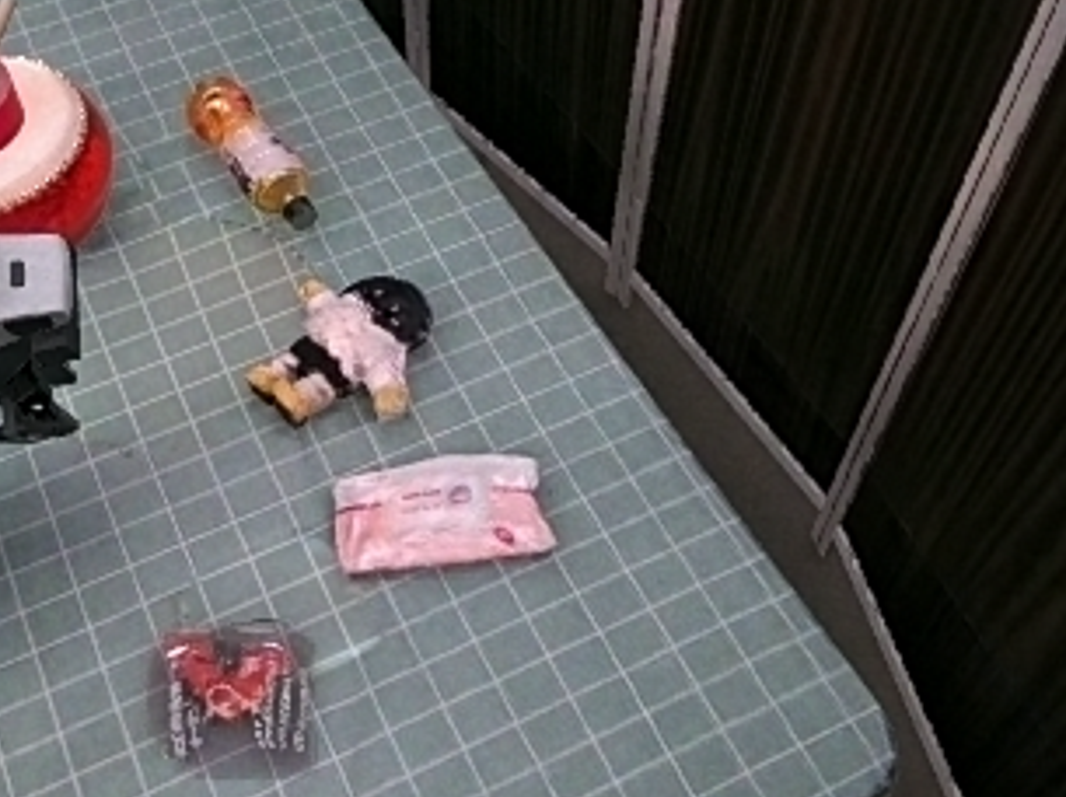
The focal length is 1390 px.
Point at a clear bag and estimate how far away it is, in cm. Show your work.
Position in the image: (263, 707)
Edges: (144, 697), (311, 697)
Size in pixels = 311 - 144 = 167 px
Real size ≈ 13.5 cm
Depth = focal length * real size / size in pixels = 1390 * 13.5 / 167 = 112.4 cm
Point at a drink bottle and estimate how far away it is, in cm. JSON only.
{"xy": [284, 180], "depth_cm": 138.8}
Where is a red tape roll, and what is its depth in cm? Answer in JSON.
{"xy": [1, 92], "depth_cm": 129.6}
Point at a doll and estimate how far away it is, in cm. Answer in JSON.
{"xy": [351, 337], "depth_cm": 128.7}
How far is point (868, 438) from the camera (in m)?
1.738
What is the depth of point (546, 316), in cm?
135.0
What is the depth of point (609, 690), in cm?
112.8
